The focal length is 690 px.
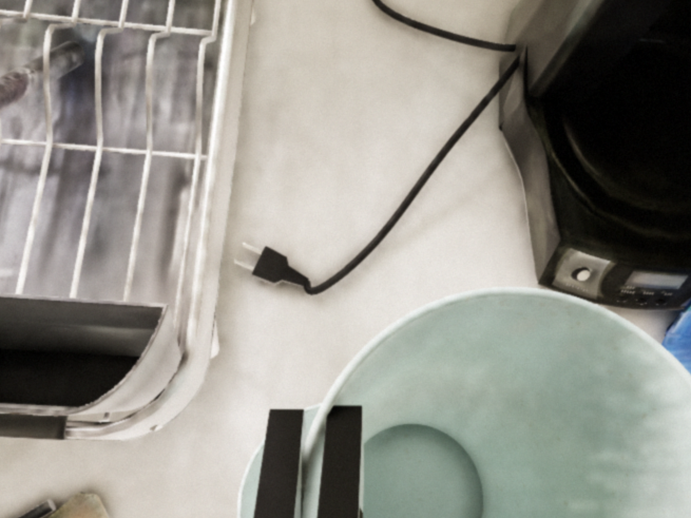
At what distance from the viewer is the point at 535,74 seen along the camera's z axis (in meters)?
0.46

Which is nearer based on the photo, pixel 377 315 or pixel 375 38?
pixel 377 315

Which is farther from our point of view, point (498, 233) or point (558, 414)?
point (498, 233)

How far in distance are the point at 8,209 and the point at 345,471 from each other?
1.352 ft

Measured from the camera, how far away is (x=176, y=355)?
38.0cm

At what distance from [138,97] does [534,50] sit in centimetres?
27.6

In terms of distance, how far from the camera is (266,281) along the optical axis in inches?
18.34

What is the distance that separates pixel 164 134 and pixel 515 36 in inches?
10.41

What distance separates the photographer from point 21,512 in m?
0.42

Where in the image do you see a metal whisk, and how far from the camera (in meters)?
[1,95], 0.388 meters

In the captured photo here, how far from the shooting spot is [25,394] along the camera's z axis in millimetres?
387

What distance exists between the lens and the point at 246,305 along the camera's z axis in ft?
1.53

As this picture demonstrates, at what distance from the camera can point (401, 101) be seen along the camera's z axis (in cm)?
52.0

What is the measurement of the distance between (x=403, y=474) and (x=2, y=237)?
330mm

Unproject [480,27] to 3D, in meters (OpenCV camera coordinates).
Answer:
(0.107, -0.183, 0.543)

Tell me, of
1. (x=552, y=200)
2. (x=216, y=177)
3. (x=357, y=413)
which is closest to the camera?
(x=357, y=413)

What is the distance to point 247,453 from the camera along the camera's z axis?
442mm

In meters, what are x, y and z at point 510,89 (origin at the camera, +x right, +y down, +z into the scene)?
(0.121, -0.125, 0.504)
